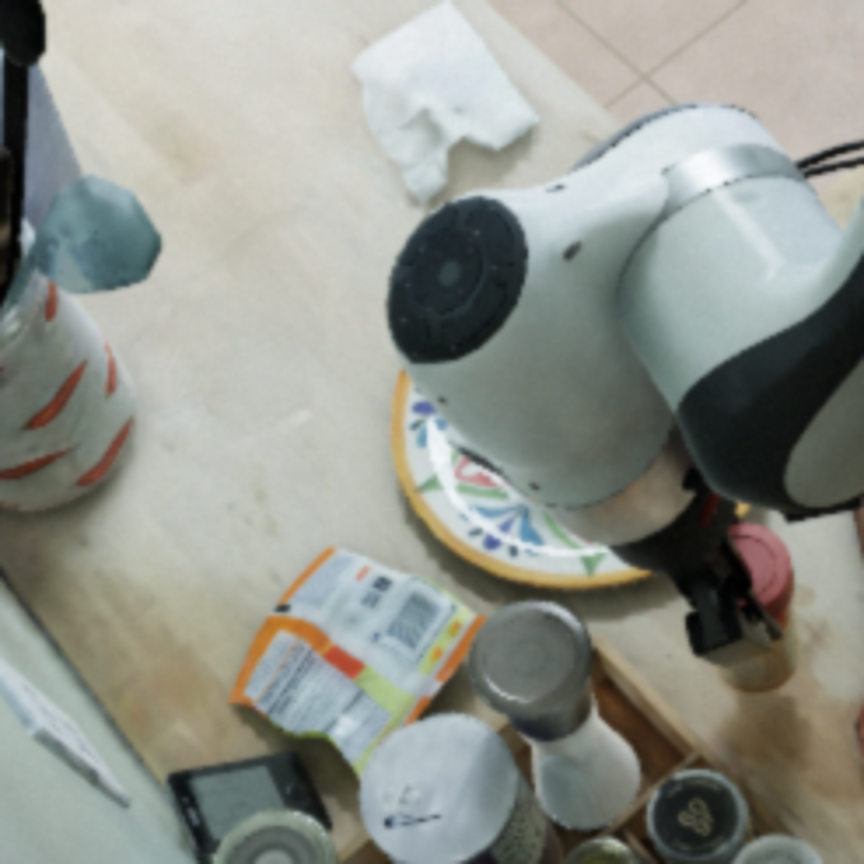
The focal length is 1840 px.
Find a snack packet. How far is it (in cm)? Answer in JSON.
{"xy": [376, 662], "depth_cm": 113.8}
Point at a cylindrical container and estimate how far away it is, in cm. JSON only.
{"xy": [491, 855], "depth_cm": 96.5}
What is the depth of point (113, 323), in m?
1.309
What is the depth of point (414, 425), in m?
1.217
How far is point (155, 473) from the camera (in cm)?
125.2
